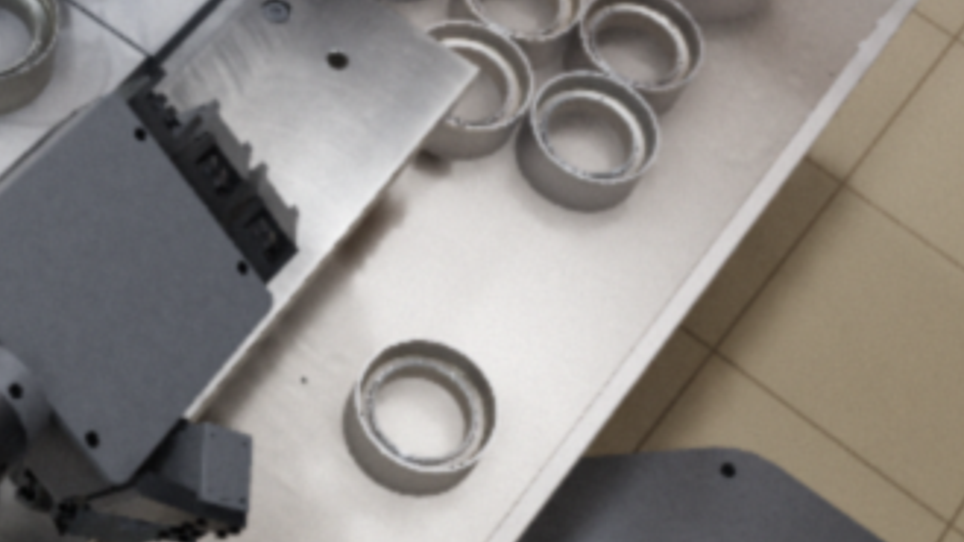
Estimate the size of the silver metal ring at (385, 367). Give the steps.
Physical size ≈ 7.7 cm
Edges: (385, 488), (456, 345)
Size in pixels = √((456 − 385)² + (488 − 345)²) = 160 px
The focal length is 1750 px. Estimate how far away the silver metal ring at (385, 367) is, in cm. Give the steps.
Distance from the camera = focal length × physical size ÷ size in pixels = 1750 × 7.7 ÷ 160 = 84.2 cm
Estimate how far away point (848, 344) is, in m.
1.869
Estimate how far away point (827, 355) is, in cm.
185.8
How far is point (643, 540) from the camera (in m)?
1.272
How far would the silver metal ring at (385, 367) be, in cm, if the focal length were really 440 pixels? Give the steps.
Distance from the camera = focal length × physical size ÷ size in pixels = 440 × 7.7 ÷ 160 = 21.2 cm
